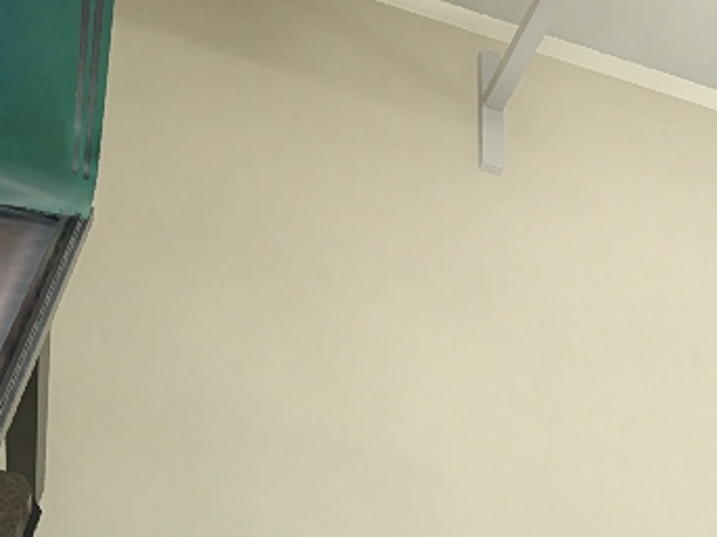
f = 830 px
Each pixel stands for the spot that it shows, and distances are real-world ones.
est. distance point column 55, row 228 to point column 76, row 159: 0.089 m
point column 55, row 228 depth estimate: 0.923 m
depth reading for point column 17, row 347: 0.789 m
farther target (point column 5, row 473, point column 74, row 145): point column 74, row 145
